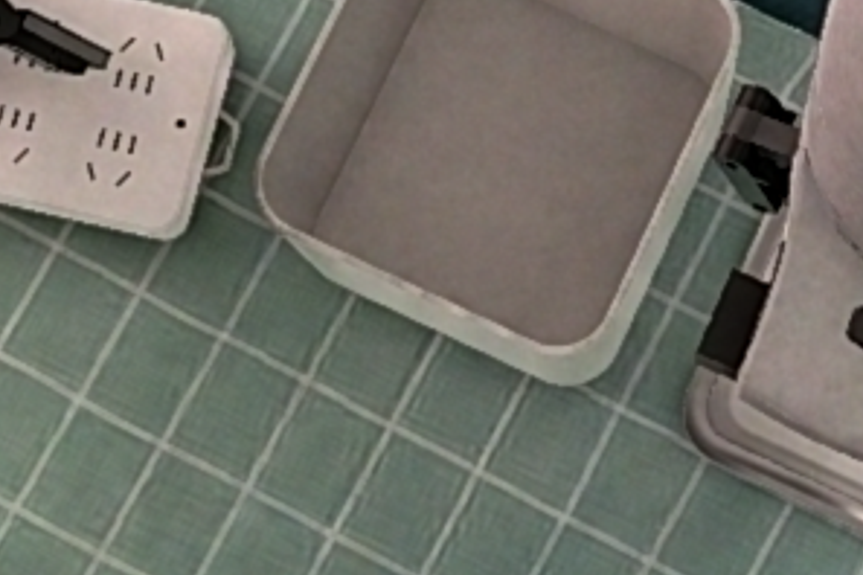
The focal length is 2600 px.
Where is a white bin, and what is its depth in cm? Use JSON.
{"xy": [565, 65], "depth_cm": 106.8}
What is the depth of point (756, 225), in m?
1.054
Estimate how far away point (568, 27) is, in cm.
107.2
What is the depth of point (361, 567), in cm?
102.2
